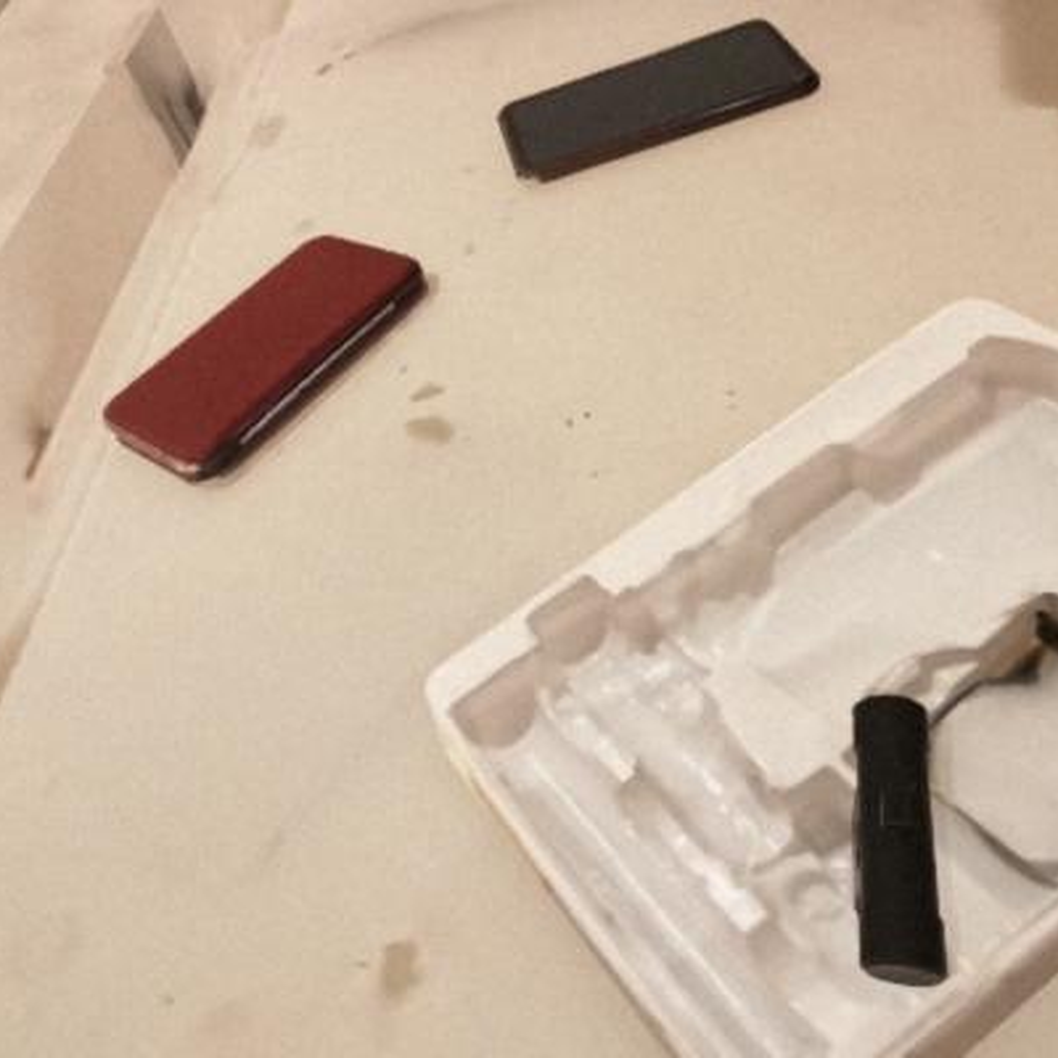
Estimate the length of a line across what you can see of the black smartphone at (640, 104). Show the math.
Physical size ≈ 16.0 cm
Endpoints: (507, 148), (798, 52)
Size in the image = √((798 − 507)² + (148 − 52)²) = 306 px
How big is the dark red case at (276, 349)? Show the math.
Physical size ≈ 15.6 cm
Endpoints: (145, 459), (394, 251)
Size in the image = √((394 − 145)² + (459 − 251)²) = 324 px
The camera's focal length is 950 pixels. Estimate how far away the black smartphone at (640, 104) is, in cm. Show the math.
Distance = focal length × physical size ÷ size in the image = 950 × 16.0 ÷ 306 = 49.7 cm
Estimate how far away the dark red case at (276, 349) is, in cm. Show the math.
Distance = focal length × physical size ÷ size in the image = 950 × 15.6 ÷ 324 = 45.7 cm
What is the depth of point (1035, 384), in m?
0.309
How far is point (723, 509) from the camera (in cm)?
29.9
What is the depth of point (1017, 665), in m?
0.266
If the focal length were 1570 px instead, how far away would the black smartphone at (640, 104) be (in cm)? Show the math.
Distance = focal length × physical size ÷ size in the image = 1570 × 16.0 ÷ 306 = 82.1 cm
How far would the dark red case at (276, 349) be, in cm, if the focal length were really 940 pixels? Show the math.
Distance = focal length × physical size ÷ size in the image = 940 × 15.6 ÷ 324 = 45.3 cm
